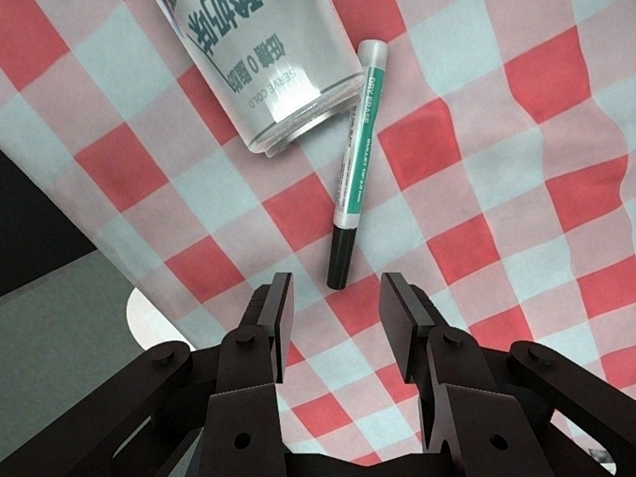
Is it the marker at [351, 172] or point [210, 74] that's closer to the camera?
point [210, 74]
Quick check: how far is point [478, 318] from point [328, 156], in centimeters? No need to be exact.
17 cm
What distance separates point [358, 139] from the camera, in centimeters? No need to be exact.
15 cm
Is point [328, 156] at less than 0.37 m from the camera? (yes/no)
yes
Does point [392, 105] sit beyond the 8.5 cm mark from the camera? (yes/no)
yes
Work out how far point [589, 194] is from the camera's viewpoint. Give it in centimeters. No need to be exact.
18 cm
